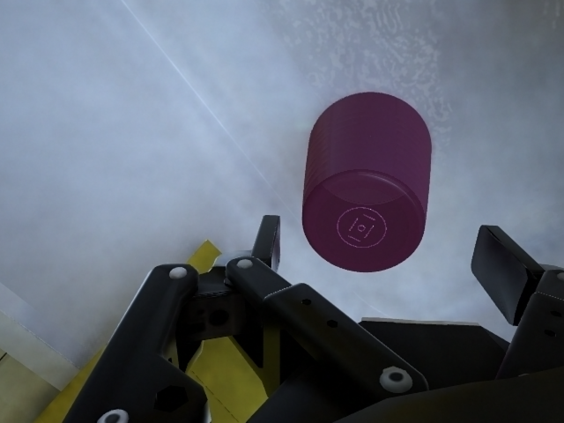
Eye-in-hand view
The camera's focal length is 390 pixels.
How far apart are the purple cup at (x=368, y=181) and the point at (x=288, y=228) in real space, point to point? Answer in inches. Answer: 4.6
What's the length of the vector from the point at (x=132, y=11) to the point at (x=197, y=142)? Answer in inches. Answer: 3.1
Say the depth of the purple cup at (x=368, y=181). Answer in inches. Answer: 6.4
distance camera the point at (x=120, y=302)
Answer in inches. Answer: 6.9
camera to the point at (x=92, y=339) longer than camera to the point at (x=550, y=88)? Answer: nope
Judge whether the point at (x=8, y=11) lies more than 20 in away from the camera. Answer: nope
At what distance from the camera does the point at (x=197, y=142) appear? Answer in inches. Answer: 9.5
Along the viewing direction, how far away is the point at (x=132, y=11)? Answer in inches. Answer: 8.8
